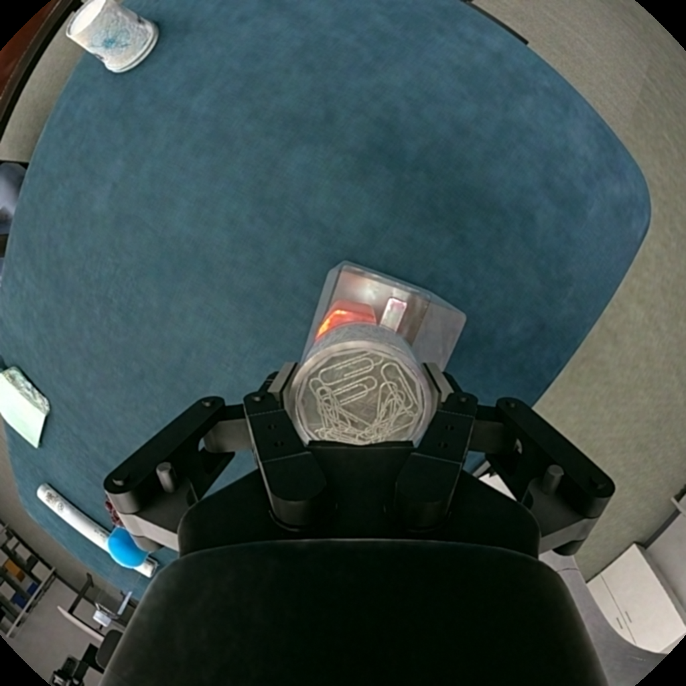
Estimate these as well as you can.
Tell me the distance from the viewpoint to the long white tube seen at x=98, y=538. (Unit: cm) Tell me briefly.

Estimated at 38.7 cm.

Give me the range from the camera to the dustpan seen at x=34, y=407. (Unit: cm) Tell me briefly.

Around 31.1 cm.

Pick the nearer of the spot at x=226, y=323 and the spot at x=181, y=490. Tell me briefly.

The spot at x=181, y=490 sits closer.

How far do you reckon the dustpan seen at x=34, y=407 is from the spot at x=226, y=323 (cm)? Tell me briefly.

Looks like 40.4 cm.

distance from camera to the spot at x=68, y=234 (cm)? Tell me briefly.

Maybe 24.8 cm.

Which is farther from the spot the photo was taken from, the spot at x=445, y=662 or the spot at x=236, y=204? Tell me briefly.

The spot at x=236, y=204 sits farther back.

